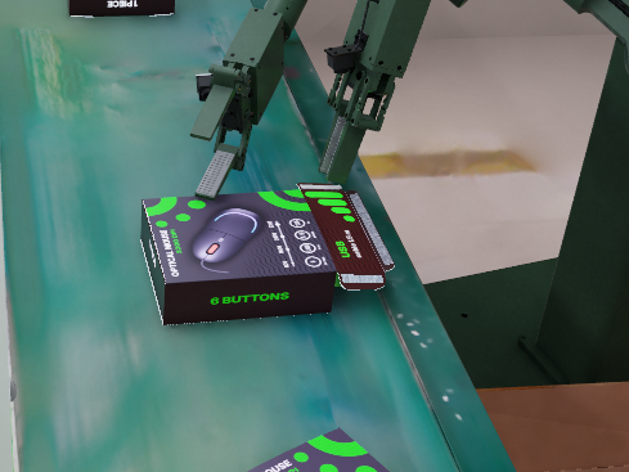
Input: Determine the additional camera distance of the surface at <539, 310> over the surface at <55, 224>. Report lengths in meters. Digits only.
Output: 0.73
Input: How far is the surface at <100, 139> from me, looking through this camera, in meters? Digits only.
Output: 1.66
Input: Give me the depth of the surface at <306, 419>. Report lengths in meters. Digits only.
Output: 1.27
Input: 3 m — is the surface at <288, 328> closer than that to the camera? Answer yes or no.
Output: Yes.
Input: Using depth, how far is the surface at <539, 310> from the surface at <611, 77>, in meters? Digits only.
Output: 0.51
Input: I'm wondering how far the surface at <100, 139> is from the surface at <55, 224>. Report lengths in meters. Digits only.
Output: 0.20
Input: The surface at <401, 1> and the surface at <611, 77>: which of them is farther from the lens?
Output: surface at <611, 77>
